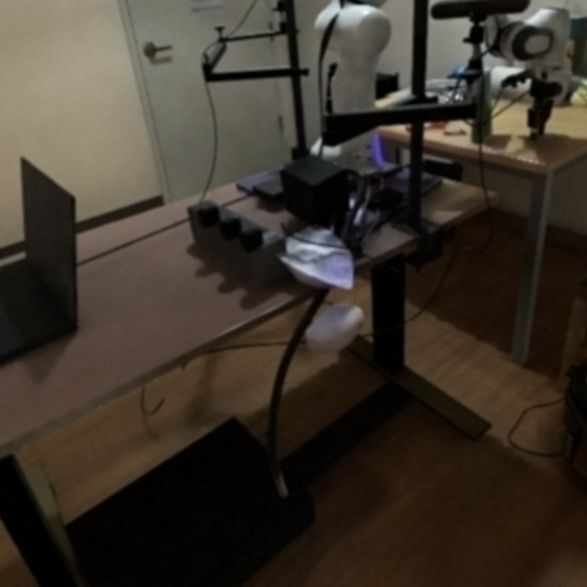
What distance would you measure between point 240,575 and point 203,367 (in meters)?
0.826

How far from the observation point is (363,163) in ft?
4.161

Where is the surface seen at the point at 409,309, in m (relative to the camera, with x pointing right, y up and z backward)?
(0.472, -0.054, -2.078)

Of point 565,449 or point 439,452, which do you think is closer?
point 565,449

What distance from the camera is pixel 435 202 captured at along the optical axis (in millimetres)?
1182

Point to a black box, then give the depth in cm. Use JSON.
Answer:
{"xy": [306, 202], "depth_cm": 107.2}

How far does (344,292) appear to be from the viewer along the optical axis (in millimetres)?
2225

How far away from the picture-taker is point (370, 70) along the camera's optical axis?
3.787 feet

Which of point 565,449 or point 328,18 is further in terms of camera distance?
point 565,449

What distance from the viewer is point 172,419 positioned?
1714 mm

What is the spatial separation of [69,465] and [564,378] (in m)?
1.530

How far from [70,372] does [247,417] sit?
37.69 inches

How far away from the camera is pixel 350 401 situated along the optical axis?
66.92 inches

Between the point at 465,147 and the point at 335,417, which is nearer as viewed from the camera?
the point at 465,147

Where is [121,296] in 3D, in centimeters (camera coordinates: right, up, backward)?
(-32.2, 0.0, -96.5)

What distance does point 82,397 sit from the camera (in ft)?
2.441

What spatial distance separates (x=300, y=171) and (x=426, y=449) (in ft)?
2.998

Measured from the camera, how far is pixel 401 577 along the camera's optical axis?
124.3 centimetres
